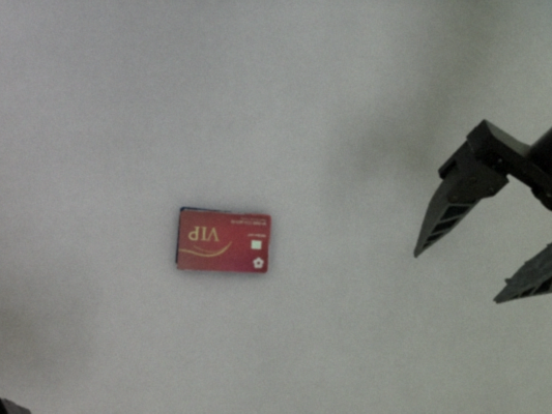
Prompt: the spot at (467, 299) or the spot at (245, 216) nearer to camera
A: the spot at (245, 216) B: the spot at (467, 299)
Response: A

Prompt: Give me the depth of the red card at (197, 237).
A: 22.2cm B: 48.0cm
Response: B

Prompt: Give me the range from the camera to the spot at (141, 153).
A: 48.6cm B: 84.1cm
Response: A

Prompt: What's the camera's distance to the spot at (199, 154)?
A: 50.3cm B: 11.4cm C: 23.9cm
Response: A

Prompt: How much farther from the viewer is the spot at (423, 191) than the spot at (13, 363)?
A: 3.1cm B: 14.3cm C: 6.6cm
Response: B

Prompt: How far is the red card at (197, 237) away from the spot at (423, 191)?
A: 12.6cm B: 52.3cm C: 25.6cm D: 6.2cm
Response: C

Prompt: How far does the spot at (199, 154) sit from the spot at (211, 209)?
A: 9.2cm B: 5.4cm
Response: B

